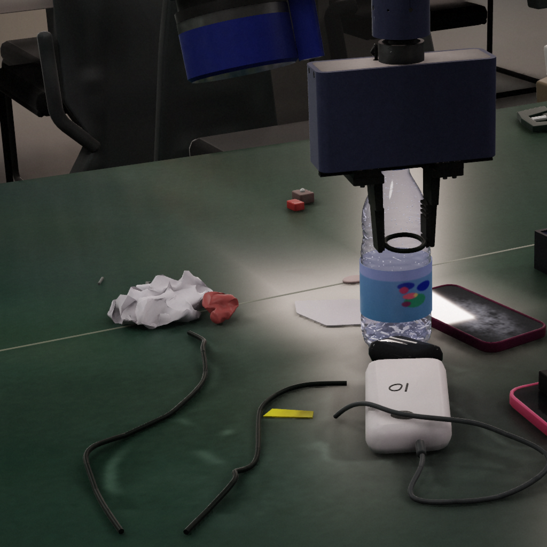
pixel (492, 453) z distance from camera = 1.25 m
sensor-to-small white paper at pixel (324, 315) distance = 1.55 m
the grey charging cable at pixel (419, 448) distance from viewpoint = 1.22 m
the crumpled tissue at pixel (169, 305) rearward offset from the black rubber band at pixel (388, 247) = 0.29 m
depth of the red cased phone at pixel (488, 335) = 1.46 m
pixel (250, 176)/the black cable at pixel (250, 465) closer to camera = the black cable at pixel (250, 465)
